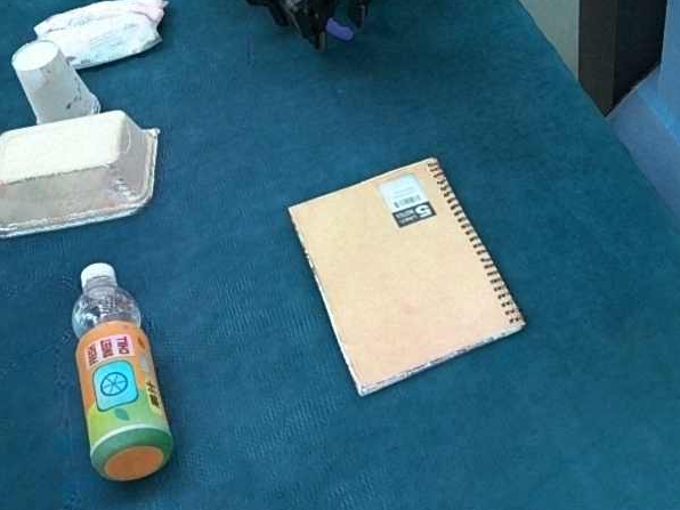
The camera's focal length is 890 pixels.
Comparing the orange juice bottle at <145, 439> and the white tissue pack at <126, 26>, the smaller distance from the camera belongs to the orange juice bottle.
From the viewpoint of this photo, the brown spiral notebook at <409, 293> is 77.6 centimetres away.
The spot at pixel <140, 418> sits 69.4 centimetres from the camera.
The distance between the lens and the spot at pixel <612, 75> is 118.7 centimetres.
